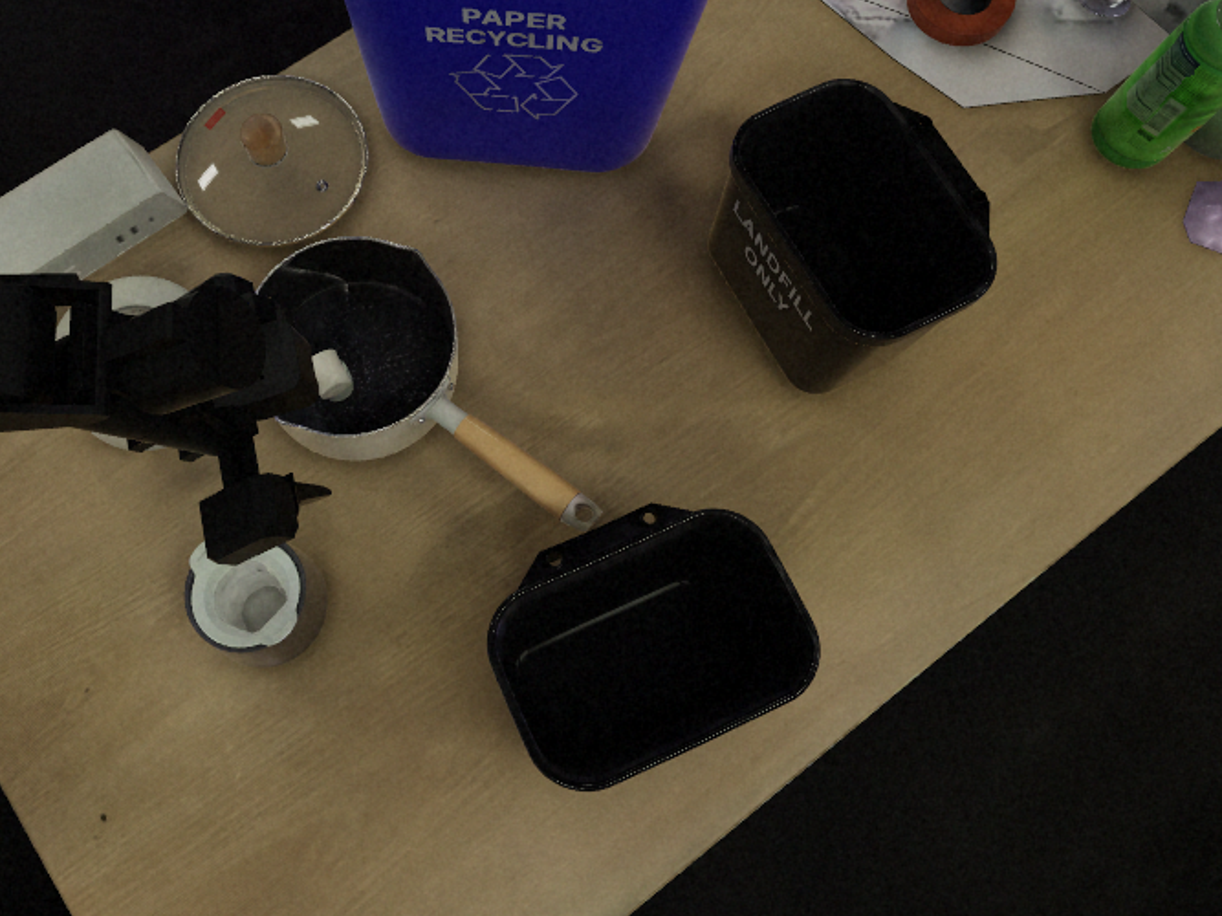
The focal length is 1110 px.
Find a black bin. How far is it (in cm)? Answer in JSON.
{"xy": [600, 625], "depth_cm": 84.4}
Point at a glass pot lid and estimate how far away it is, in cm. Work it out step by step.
Location: (314, 171)
Opposite edges: (176, 161), (367, 161)
Span in pixels = 367 - 176 = 191 px
True span ≈ 16.8 cm
Distance = focal length · true span / span in pixels = 1110 · 16.8 / 191 = 97.6 cm
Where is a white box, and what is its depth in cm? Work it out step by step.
Location: (0, 239)
Opposite edges: (33, 175), (93, 272)
Span in pixels = √((93 - 33)² + (272 - 175)²) = 114 px
True span ≈ 9.2 cm
Distance = focal length · true span / span in pixels = 1110 · 9.2 / 114 = 89.6 cm
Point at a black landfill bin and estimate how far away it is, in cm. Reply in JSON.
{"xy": [821, 187], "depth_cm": 92.3}
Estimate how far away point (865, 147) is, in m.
0.84
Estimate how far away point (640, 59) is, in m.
0.79
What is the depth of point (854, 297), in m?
0.93
